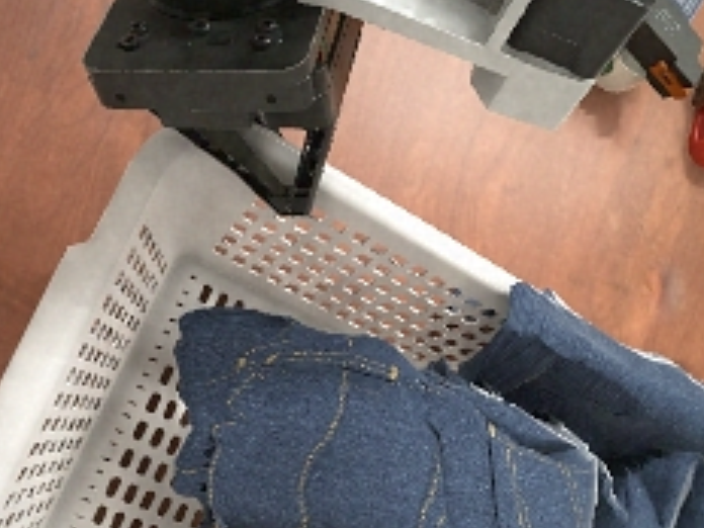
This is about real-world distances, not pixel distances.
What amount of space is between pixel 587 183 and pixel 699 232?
103mm

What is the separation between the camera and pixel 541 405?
0.349 meters

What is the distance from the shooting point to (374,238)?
0.308m

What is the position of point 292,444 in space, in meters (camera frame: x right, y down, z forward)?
(-0.023, 0.070, 0.264)

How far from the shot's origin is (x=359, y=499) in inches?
9.81

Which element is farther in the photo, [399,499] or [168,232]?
[168,232]

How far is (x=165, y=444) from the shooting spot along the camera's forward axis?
0.354 m

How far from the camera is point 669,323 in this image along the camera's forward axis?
50.9 cm

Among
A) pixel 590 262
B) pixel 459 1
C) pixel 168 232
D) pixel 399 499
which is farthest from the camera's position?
pixel 590 262

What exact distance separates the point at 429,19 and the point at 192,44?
6.4 cm

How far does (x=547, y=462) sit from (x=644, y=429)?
0.095 meters

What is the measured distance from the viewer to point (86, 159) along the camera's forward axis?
1.194 ft

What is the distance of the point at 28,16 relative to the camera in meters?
0.362

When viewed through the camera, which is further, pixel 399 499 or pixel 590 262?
pixel 590 262

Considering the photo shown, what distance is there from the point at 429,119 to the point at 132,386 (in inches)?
9.29

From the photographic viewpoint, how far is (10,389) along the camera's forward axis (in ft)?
0.776

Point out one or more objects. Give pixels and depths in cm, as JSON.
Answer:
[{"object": "blue trousers", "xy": [587, 471], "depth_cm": 28.4}]

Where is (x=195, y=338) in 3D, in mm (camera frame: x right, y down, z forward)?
(-71, 35, 314)
